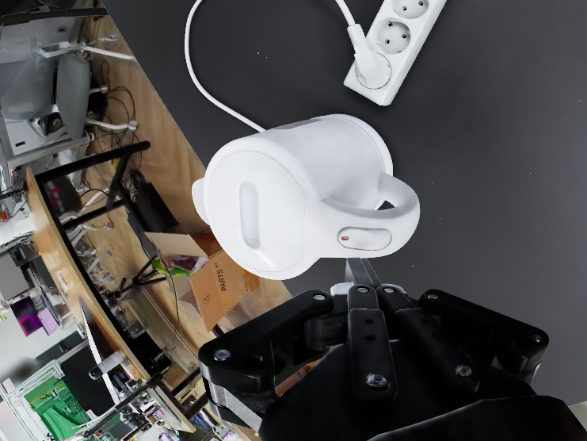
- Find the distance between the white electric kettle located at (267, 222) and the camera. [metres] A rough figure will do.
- Around 0.24 metres.
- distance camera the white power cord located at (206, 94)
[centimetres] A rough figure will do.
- Around 45 centimetres.
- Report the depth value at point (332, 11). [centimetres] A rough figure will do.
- Around 31 centimetres.
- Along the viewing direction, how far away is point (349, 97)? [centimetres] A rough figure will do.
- Around 35 centimetres.
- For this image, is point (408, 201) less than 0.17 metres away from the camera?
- Nope.
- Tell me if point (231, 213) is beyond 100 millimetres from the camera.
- Yep.
